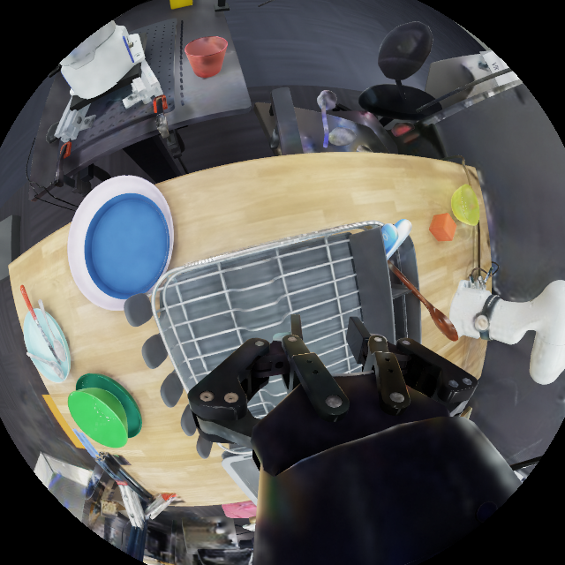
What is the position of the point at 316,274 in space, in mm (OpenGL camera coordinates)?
(57, 13, -357)

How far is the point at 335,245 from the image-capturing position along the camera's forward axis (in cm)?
35.6

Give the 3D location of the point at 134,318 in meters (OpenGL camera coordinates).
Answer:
(-0.178, -0.043, -0.215)

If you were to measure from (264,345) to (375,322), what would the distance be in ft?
0.849

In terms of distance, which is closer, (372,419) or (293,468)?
(293,468)

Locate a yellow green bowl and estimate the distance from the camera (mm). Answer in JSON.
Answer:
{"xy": [466, 210], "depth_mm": 468}

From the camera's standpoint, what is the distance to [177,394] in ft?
0.834

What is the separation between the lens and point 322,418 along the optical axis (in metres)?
0.064

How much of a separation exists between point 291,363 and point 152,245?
335 millimetres

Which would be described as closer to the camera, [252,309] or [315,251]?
[252,309]

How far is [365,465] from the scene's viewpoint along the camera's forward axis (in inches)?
1.11

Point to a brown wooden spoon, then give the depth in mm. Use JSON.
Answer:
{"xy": [436, 314], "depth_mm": 249}

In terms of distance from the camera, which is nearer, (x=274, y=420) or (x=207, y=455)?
(x=274, y=420)

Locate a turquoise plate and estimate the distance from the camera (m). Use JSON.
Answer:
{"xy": [53, 328], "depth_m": 0.280}

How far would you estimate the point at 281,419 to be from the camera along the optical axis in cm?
6.6

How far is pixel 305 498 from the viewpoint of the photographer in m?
0.027

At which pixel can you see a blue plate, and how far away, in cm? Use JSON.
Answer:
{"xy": [121, 240], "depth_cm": 30.7}

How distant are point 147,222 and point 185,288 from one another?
0.137m

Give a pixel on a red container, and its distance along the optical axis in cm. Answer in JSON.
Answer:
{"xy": [207, 65], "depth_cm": 25.2}

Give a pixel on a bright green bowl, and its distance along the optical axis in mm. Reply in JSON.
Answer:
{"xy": [102, 428], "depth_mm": 293}

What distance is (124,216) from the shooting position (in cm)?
30.4

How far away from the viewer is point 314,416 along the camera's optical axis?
6.6cm

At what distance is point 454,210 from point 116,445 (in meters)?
1.032
